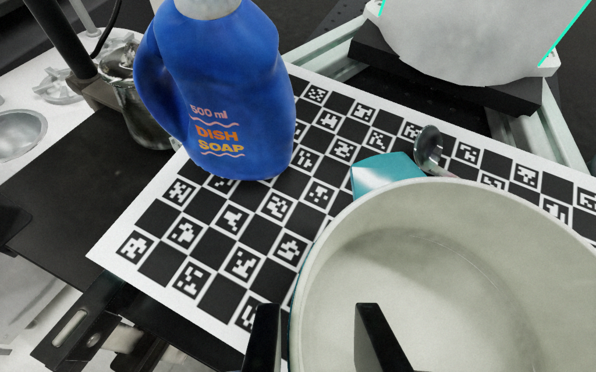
I need the distance between the fingertips and the blue bottle seen at (194,66).
(A) 5cm
(B) 15cm
(C) 10cm
(D) 7cm
-> C
I need the distance between the fingertips and the spot at pixel (258,98).
(A) 17cm
(B) 5cm
(C) 9cm
(D) 30cm
-> C
I need the distance between the fingertips and the spot at pixel (199,109).
(A) 15cm
(B) 10cm
-> B
I need the distance between the fingertips and the spot at pixel (165,117).
(A) 12cm
(B) 19cm
(C) 50cm
(D) 31cm
-> A
